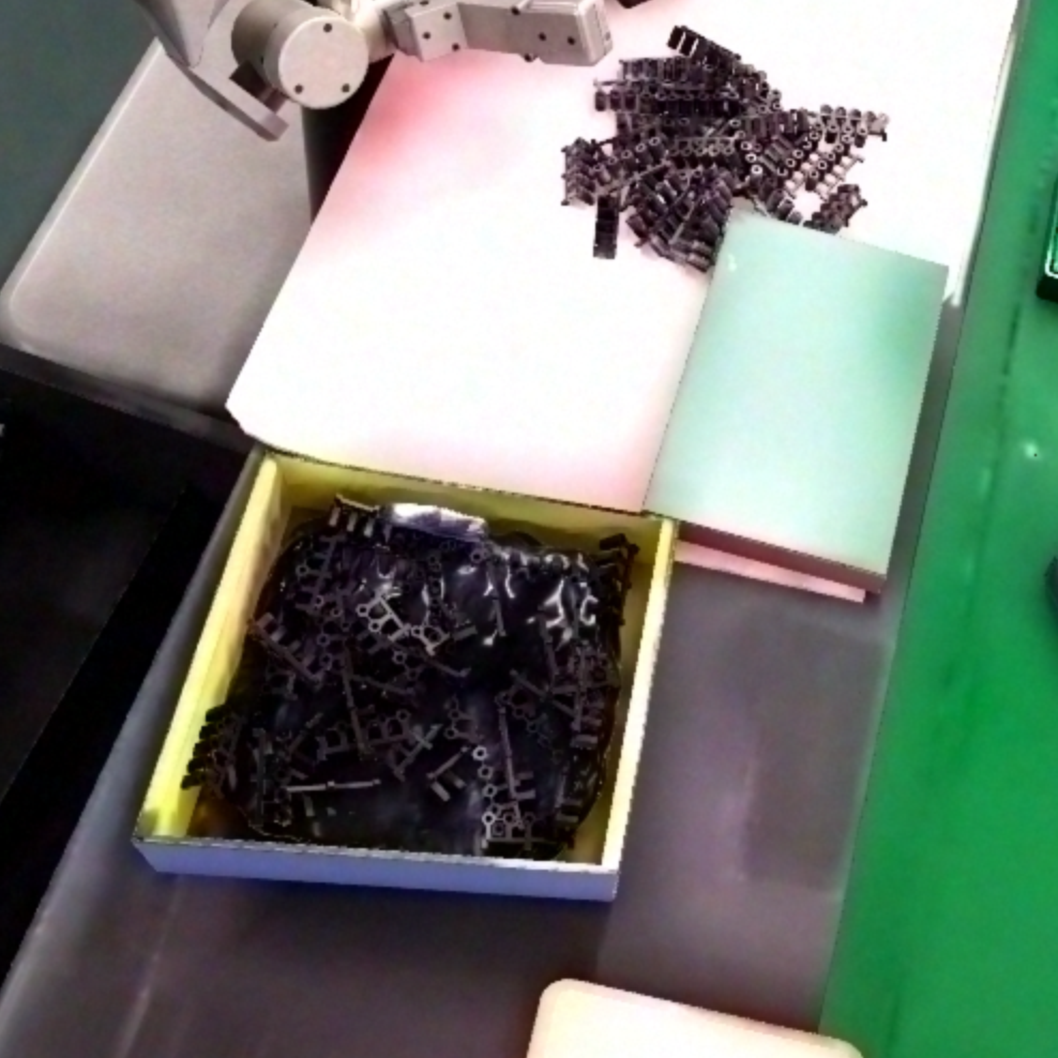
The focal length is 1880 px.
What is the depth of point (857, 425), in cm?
111.8
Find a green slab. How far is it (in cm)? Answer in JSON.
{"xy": [834, 431], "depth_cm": 111.3}
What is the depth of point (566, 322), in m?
1.157
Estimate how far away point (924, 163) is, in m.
1.275
